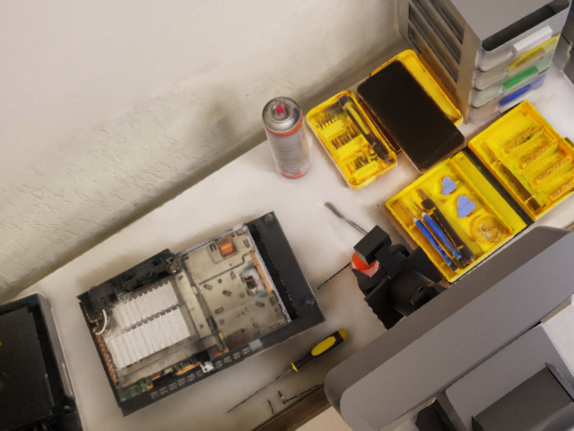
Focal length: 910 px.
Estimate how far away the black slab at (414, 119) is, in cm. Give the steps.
Physical span ≈ 17.3 cm
Edges: (376, 71), (445, 159)
Span in the image = √((445 - 376)² + (159 - 71)²) = 112 px
Depth = focal length · physical span / span in the image = 910 · 17.3 / 112 = 140.6 cm
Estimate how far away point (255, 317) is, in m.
1.24
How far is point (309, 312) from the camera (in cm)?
123.3
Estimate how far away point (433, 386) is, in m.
0.51
